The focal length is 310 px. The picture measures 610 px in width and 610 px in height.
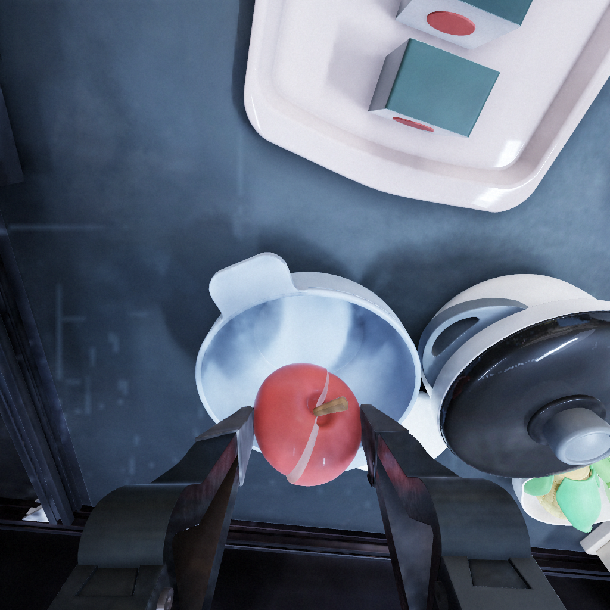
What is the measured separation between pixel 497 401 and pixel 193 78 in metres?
0.21

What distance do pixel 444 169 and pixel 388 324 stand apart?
0.281 feet

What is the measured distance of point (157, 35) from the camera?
0.14 metres

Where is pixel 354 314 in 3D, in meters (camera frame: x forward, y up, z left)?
(0.202, -0.006, -0.032)

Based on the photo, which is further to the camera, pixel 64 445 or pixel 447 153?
pixel 64 445

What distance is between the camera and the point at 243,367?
0.682ft

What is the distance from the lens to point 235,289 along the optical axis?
0.451 feet

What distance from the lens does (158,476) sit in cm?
29.6

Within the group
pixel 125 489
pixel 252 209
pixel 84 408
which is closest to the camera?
pixel 125 489

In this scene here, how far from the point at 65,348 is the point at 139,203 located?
12.7 cm

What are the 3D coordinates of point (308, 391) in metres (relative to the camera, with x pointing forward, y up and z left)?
(0.136, -0.037, -0.001)

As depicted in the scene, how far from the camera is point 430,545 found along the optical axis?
0.10m

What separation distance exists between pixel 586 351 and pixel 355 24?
170 mm

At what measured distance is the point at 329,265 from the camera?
0.620 ft

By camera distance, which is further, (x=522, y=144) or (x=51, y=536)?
(x=51, y=536)

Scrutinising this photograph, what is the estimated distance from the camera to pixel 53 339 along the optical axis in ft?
0.71

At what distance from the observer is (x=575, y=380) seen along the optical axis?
141 millimetres
